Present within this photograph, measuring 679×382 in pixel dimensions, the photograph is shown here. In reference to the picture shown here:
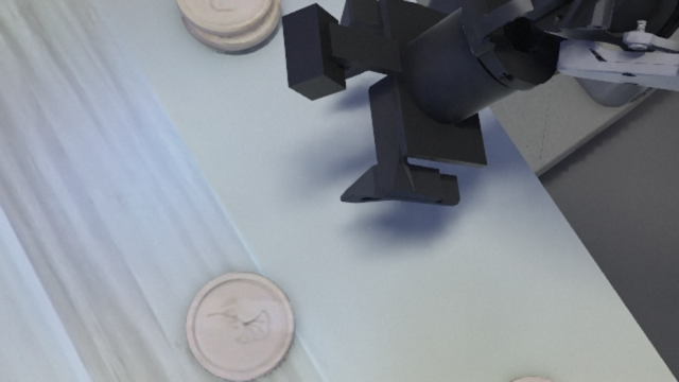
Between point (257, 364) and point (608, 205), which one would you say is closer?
point (257, 364)

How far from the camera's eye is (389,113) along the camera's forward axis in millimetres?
444

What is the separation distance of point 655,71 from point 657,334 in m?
1.159

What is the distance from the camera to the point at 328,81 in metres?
0.395

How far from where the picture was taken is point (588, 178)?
56.74 inches

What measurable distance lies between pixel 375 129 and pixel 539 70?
0.101m

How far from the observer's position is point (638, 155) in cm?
146.9

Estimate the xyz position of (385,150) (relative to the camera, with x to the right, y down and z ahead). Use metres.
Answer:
(0.027, -0.024, 0.445)

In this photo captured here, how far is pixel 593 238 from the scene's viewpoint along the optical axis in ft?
4.615

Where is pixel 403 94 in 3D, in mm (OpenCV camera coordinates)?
(37, -56, 437)

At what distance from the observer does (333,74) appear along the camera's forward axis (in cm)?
39.8

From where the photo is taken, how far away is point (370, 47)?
0.411 metres

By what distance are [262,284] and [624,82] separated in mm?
294

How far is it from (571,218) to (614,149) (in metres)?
0.175

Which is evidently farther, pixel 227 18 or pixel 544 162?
pixel 544 162

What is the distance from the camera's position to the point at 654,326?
1370 mm

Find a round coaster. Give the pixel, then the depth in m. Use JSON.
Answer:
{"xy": [271, 19], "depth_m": 0.608}

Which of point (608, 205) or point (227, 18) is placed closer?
point (227, 18)
